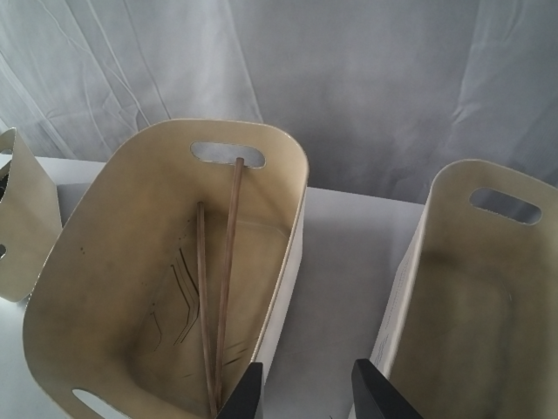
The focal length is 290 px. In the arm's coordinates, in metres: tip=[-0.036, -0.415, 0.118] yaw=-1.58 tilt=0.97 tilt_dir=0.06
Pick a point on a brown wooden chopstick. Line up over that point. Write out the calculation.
Brown wooden chopstick: pixel (222, 330)
Where the gripper would land: (310, 378)
Gap right in the image ≈ -0.076 m
Gap up in the image ≈ 0.042 m
Image right, in the arm's axes = (cos(yaw), sin(yaw)) = (cos(-1.58), sin(-1.58)) = (-0.009, -1.000)
Image up, in the arm's axes = (-sin(yaw), cos(yaw)) = (1.000, -0.009)
Move = gap right × image right + gap up × image up = -0.076 × (-0.009, -1.000) + 0.042 × (1.000, -0.009) = (0.043, 0.076) m
New position = tip + move = (-0.036, -0.415) + (0.043, 0.076) = (0.007, -0.339) m
Length of the move = √(0.043² + 0.076²) = 0.087 m
Already lined up (within 0.02 m)? 0.087 ≥ 0.02, so no
